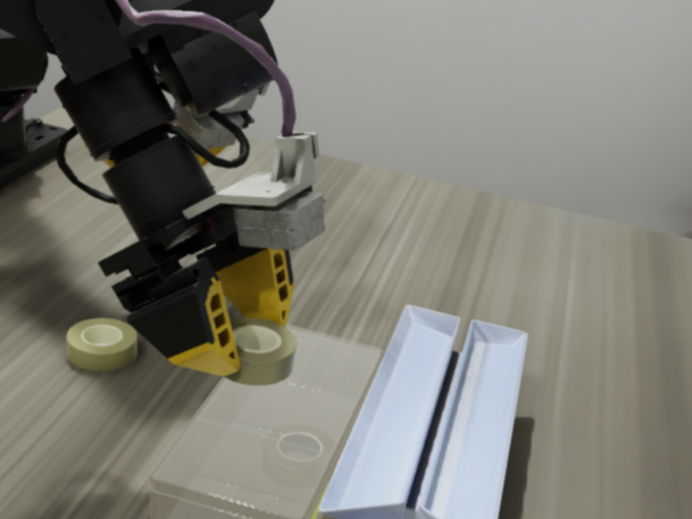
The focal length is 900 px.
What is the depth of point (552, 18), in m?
2.186
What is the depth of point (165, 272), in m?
0.536
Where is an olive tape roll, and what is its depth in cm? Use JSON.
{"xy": [270, 366], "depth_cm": 57.5}
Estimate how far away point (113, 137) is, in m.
0.533
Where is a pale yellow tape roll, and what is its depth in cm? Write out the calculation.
Position in the image: (102, 339)
Edges: (66, 344), (136, 344)
Apparent size = 136 − 66 = 70 px
Actual size ≈ 5.4 cm
Distance from the camera = focal length × actual size ÷ apparent size = 900 × 5.4 ÷ 70 = 69.4 cm
